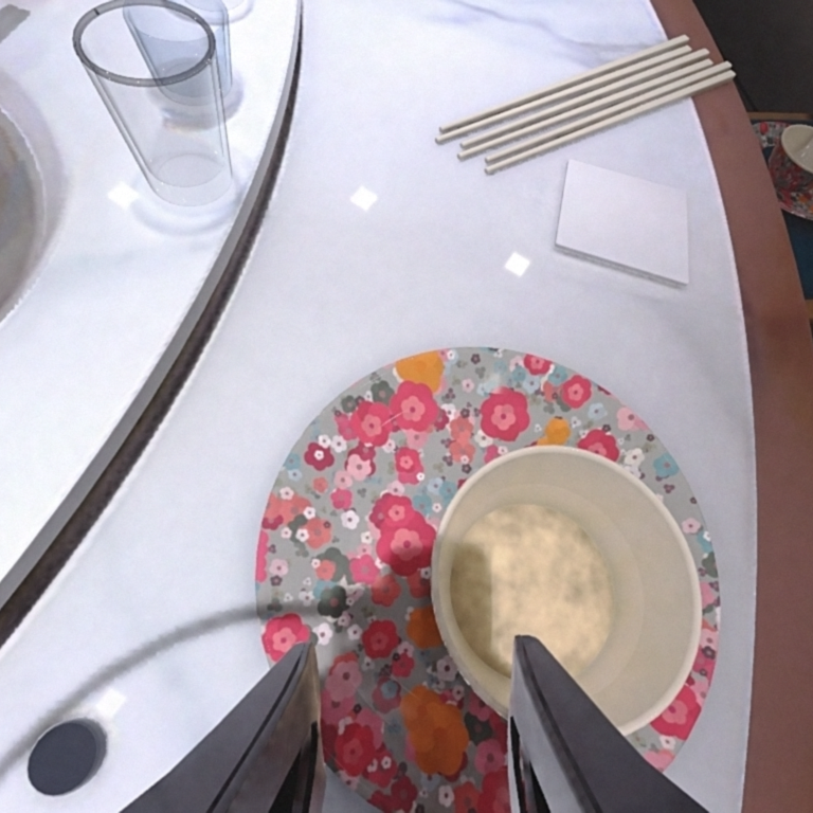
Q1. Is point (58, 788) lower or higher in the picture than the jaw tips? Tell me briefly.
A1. In the picture, point (58, 788) appears lower than the jaw tips.

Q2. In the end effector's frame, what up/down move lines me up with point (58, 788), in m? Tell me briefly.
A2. It's 0.123 metres down in the gripper's frame.

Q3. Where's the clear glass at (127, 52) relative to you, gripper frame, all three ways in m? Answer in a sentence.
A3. Using the gripper's own axes, the move from the fingertips to the clear glass at (127, 52) is 0.129 metres left, 0.145 metres up and 0.212 metres forward.

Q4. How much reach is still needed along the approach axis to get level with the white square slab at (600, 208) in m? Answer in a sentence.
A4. For the fingertips to be even with the white square slab, the arm must advance 0.315 metres.

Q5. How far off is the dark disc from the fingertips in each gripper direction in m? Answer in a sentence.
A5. Your fingertips get to the dark disc if you move the hand 0.131 metres left, 0.113 metres down and 0.078 metres forward.

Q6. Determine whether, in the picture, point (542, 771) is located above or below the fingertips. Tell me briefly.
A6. In the picture, point (542, 771) is below the fingertips.

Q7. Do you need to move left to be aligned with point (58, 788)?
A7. Yep.

